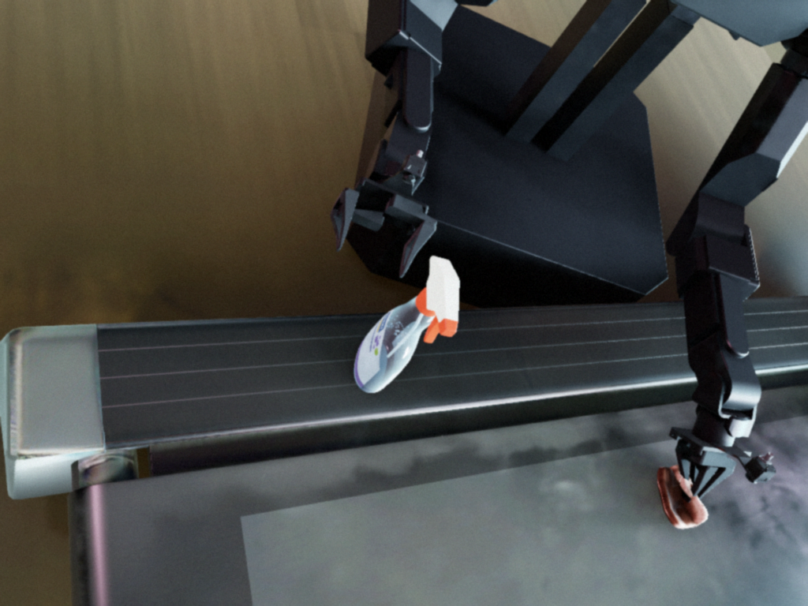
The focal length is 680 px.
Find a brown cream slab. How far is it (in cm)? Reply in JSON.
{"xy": [677, 510], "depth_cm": 100.8}
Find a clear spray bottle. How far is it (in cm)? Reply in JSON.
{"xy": [402, 331], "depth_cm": 80.8}
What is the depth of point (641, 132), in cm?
153.0
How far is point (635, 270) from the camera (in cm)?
130.4
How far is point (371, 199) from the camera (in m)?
0.937
